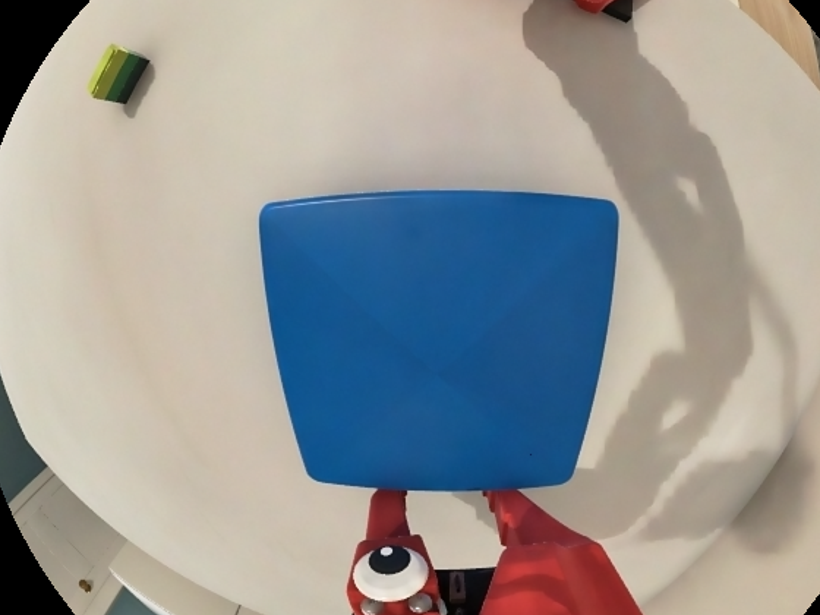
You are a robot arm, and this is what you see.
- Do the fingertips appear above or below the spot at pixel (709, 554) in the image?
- above
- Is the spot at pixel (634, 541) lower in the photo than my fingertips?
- yes
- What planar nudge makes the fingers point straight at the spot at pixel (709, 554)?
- right 316 millimeters, then down 213 millimeters
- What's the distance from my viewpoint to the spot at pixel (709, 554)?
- 212 millimeters
